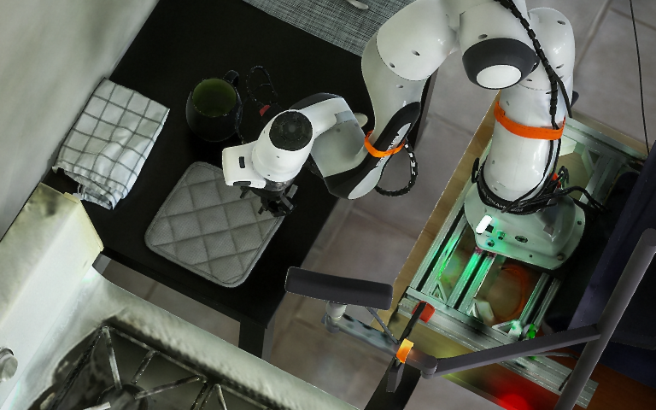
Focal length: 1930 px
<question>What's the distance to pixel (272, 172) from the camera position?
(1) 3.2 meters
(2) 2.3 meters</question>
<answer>1</answer>
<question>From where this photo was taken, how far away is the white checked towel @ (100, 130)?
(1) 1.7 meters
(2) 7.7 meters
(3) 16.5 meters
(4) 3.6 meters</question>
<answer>4</answer>
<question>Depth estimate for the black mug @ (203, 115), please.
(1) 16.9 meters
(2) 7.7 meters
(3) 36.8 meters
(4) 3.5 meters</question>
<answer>4</answer>
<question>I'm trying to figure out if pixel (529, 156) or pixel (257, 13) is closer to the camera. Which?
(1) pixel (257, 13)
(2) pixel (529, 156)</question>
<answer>2</answer>
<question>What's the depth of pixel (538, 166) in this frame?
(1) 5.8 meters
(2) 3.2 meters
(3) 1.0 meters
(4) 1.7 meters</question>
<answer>2</answer>
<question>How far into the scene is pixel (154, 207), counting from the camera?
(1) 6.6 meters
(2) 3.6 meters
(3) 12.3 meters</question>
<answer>2</answer>
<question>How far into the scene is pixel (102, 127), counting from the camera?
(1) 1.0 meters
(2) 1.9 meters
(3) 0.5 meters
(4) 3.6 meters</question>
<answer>4</answer>
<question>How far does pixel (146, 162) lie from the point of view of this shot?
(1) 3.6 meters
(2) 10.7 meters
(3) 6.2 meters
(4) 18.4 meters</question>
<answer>1</answer>
